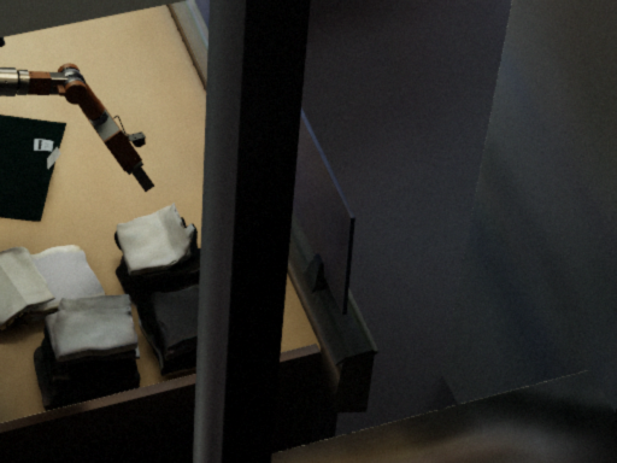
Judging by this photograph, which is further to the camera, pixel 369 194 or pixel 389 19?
pixel 389 19

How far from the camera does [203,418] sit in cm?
348.0

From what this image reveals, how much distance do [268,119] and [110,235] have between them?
177.0cm

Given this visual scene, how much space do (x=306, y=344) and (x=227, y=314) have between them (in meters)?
1.266

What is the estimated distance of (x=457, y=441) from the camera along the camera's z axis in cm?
426.4

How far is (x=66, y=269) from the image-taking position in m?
4.457

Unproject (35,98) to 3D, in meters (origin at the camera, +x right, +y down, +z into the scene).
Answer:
(-0.626, -0.305, 4.828)

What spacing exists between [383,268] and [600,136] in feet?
4.976

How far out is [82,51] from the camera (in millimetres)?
4939

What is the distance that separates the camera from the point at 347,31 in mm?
6119

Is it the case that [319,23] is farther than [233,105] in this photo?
Yes

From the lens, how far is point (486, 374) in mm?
5008

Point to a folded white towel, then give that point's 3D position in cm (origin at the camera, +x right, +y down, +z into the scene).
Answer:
(158,240), at (-31.8, 1.9, 446.4)

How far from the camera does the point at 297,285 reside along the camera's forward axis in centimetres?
452.4

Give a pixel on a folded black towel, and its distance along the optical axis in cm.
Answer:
(174, 275), 441.9 cm

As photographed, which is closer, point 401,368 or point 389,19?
point 401,368

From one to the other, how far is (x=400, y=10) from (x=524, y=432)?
7.168 ft

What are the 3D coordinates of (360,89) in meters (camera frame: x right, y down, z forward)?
(0.148, -0.401, 5.965)

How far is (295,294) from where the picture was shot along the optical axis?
4490 mm
